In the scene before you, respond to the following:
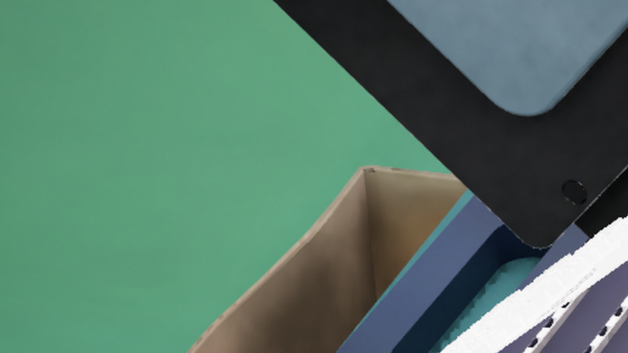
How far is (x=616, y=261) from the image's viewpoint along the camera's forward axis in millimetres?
392

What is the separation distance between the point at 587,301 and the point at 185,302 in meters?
1.56

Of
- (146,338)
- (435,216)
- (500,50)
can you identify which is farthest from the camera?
(146,338)

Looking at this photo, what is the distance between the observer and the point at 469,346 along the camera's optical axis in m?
0.44

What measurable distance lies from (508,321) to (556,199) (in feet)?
0.93

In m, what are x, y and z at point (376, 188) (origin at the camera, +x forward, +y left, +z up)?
(1.886, -0.033, -0.006)

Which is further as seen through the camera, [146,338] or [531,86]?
[146,338]

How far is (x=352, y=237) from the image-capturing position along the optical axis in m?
1.87

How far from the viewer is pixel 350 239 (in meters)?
1.87

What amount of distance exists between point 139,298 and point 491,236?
153.4 centimetres

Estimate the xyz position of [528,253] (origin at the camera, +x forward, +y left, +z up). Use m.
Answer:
(1.003, -0.061, -0.022)

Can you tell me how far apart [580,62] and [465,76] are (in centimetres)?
3.0

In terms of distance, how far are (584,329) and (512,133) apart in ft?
0.83

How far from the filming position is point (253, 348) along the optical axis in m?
1.78

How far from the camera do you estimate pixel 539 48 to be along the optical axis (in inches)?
26.66

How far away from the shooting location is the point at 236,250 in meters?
2.56

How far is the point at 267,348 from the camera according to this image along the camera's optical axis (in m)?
1.79

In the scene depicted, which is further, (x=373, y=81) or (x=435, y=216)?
(x=435, y=216)

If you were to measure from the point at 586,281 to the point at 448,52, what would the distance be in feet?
0.93

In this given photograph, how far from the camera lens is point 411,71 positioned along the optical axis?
27.60 inches

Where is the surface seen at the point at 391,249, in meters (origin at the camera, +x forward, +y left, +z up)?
(1.900, -0.042, -0.039)

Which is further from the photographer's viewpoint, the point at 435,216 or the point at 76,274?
the point at 76,274

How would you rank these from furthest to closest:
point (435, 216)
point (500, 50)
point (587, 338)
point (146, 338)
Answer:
point (146, 338)
point (435, 216)
point (587, 338)
point (500, 50)
